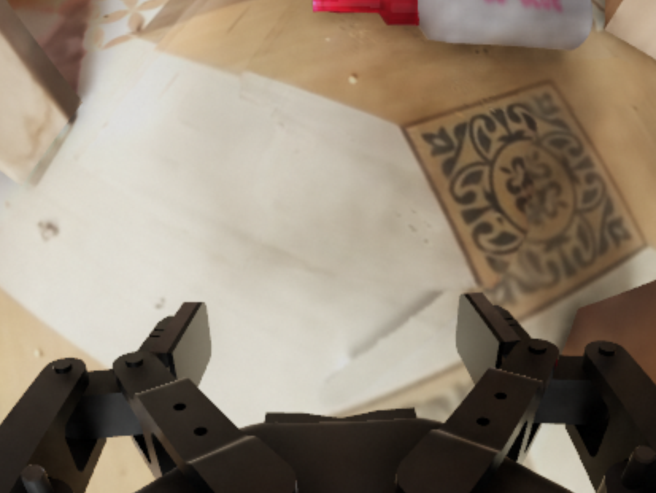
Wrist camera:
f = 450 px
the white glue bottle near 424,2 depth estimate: 0.207 m
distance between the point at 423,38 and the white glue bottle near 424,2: 0.033 m
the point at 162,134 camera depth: 0.216 m
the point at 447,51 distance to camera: 0.237 m
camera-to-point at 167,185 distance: 0.207 m
